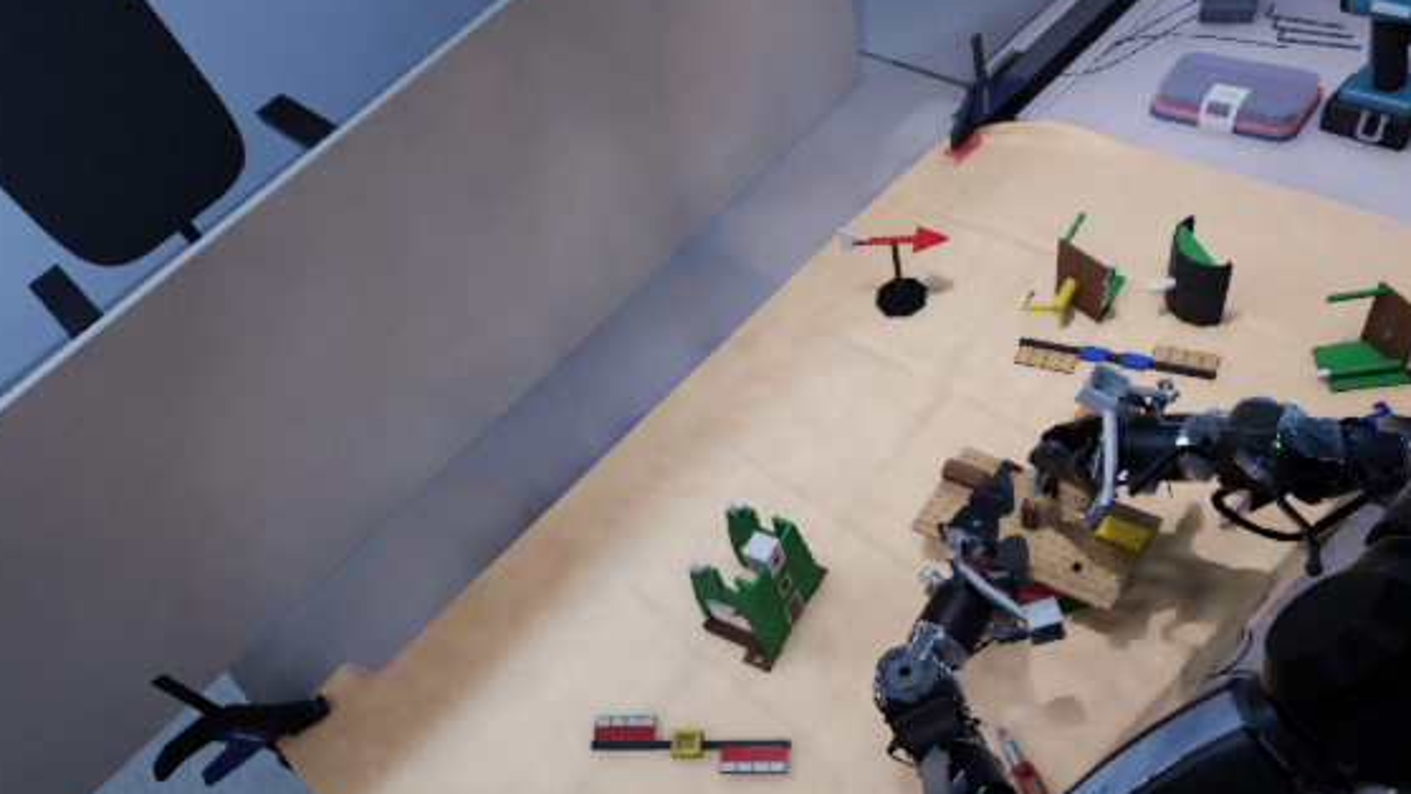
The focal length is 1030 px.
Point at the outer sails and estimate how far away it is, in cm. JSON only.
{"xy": [777, 752], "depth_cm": 105.6}
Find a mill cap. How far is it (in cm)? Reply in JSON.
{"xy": [1202, 307], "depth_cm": 117.1}
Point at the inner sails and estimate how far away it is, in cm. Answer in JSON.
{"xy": [1053, 357], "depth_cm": 123.0}
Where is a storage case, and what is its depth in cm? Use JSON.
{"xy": [1247, 112], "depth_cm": 131.4}
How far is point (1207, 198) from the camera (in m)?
1.30
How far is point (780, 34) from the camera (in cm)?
144.7
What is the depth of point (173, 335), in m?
1.07
